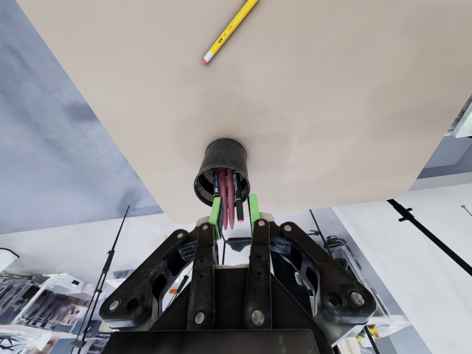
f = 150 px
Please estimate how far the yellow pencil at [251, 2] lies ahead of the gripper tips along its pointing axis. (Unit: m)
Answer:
roughly 0.116m
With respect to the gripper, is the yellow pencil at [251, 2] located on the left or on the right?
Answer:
right
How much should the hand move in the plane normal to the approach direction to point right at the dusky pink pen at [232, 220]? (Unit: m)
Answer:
0.005m left, 0.058m down
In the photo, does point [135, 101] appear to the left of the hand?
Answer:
yes
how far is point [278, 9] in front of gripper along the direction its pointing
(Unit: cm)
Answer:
roughly 12.4cm
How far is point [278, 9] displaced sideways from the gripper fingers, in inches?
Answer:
2.0in right
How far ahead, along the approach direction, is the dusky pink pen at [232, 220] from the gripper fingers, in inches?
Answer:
roughly 1.3in
